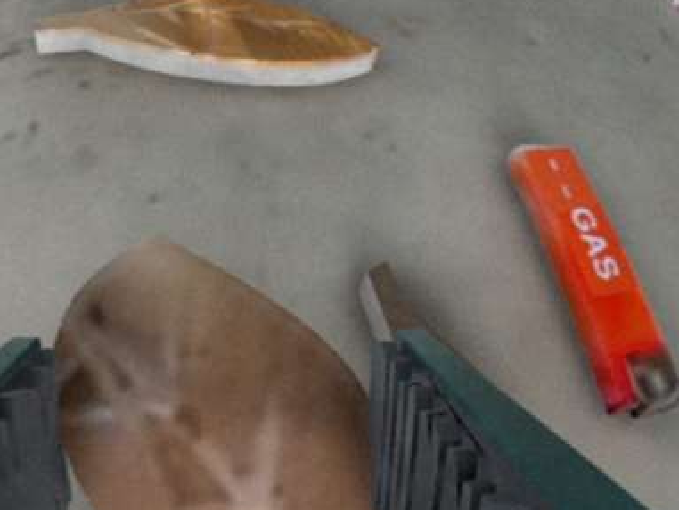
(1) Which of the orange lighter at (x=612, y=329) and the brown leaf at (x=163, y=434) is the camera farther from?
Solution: orange lighter
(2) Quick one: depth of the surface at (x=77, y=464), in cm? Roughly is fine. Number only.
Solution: 7
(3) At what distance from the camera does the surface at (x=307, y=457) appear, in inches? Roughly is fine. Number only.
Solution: 3
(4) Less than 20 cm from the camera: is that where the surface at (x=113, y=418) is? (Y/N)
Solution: Y
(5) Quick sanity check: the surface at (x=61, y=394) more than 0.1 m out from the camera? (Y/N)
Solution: N
